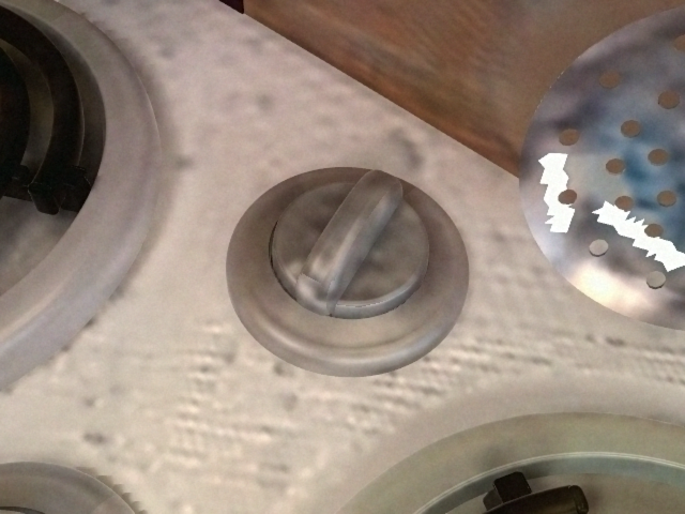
Input: Less than 20 centimeters between the lens and the hanging strainer ladle at (610, 270)? Yes or no?
Output: Yes.
Input: How far does the stove knob at (349, 261) lie from the point of view of this shot?
Output: 15.2 centimeters.
Input: Looking at this photo, is the spot at pixel (316, 232) or the spot at pixel (585, 153) farther from where the picture was taken?
Output: The spot at pixel (316, 232).
